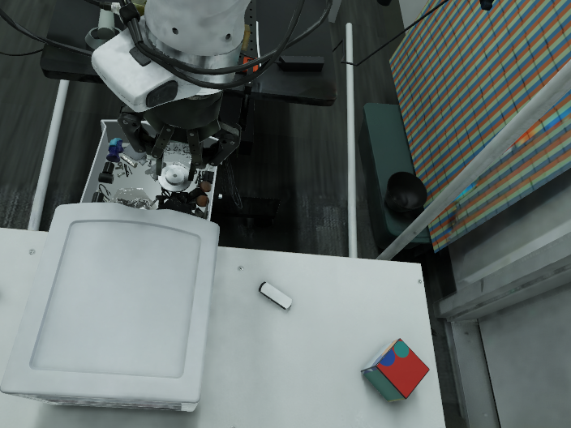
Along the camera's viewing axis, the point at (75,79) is 84.7 cm out.
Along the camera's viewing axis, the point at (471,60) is 138.6 cm out.
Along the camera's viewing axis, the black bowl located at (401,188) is 160.2 cm out.
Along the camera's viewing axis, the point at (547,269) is 116.5 cm out.
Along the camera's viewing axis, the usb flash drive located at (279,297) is 65.2 cm out.
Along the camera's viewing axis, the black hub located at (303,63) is 93.5 cm out.
